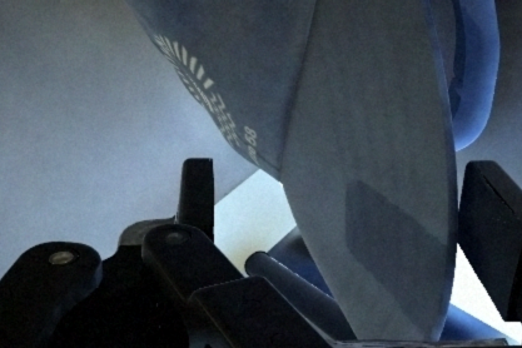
The spot at (332,210) lies ahead of the gripper tips, along the gripper axis, by 0.7 inches.
The Euclidean distance from the gripper fingertips to the spot at (267,272) is 12.6 inches.
The spot at (337,182) lies roughly 0.7 inches from the fingertips.
To point straight at the spot at (332,210), the robot's hand shifts in its camera picture down.
